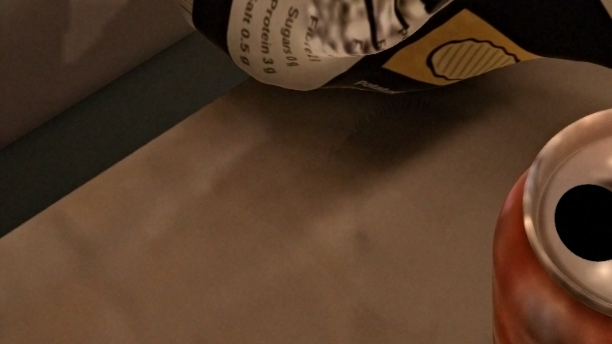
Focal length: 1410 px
In this image, is pixel (344, 14) over 600mm away from the camera? True or false?
Answer: false
How far does the camera sit from pixel (24, 127) (millimetres)?
Answer: Depth: 765mm.
What's the camera's distance to pixel (389, 1) (millimetres)?
Answer: Pixel (389, 1) sits about 382mm away.
Please identify which of pixel (166, 8) and pixel (564, 48) is nearest the camera.
Answer: Pixel (564, 48) is closer to the camera.
Along the viewing direction, how far away is pixel (464, 16) (millimetres)?
Answer: 426mm or so.
depth of pixel (461, 52)
I need it in millimetres.
Answer: Somewhere near 444mm.
